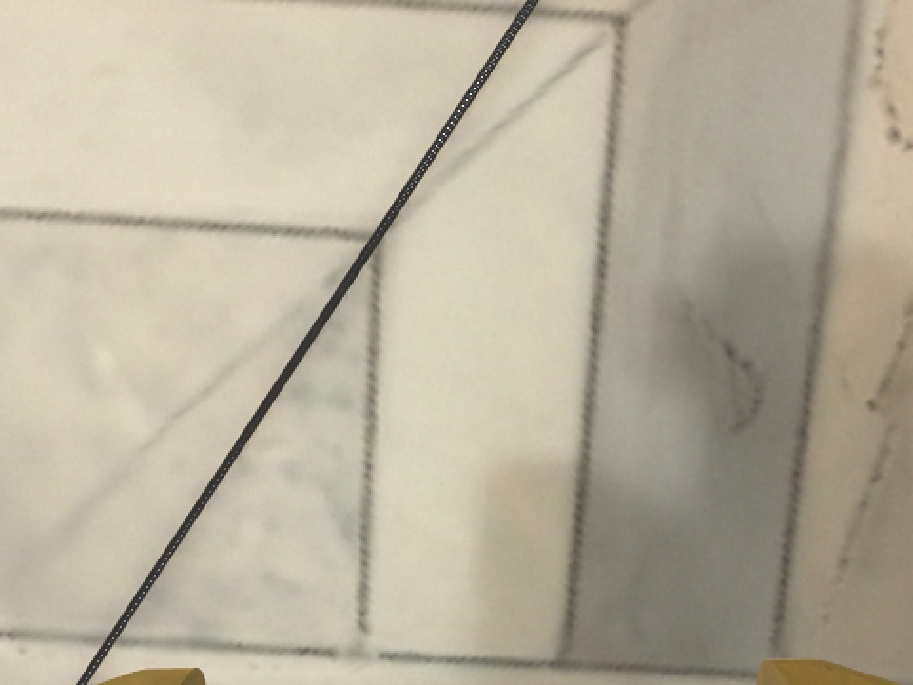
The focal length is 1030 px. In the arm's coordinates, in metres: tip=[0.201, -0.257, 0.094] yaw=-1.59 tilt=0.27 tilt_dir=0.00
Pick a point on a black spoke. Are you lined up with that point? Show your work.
Black spoke: pixel (267, 402)
Spot straight below the gripper: (478, 340)
Offset right in the image ≈ -0.054 m
Offset up in the image ≈ -0.015 m
Image right, in the arm's axes = (cos(yaw), sin(yaw)) = (cos(-1.59), sin(-1.59)) = (-0.019, -1.000)
Image up, in the arm's axes = (-sin(yaw), cos(yaw)) = (1.000, -0.019)
Move = offset right × image right + offset up × image up = -0.054 × (-0.019, -1.000) + (-0.015) × (1.000, -0.019) = (-0.014, 0.054) m
New position = tip + move = (0.201, -0.257) + (-0.014, 0.054) = (0.187, -0.203) m
Distance to move = √((-0.014)² + 0.054²) = 0.056 m
Lined up (within 0.02 m)? 0.056 ≥ 0.02, so no
